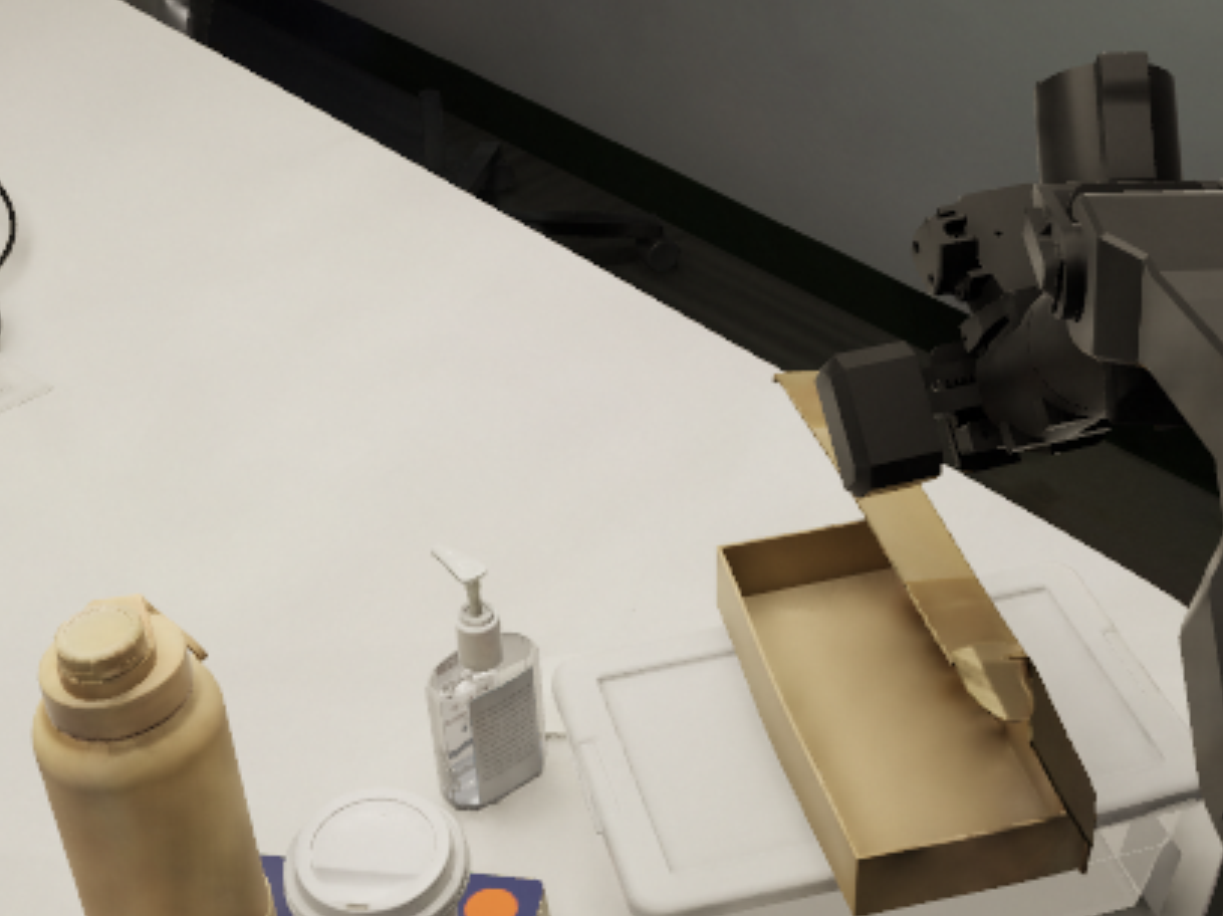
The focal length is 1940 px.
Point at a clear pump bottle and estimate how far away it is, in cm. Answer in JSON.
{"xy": [486, 694], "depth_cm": 114.8}
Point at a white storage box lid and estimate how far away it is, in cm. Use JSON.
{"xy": [682, 712], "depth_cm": 109.8}
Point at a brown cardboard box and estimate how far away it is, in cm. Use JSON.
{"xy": [986, 803], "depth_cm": 103.4}
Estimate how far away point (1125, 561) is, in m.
2.546
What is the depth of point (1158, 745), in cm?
107.6
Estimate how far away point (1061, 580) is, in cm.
119.1
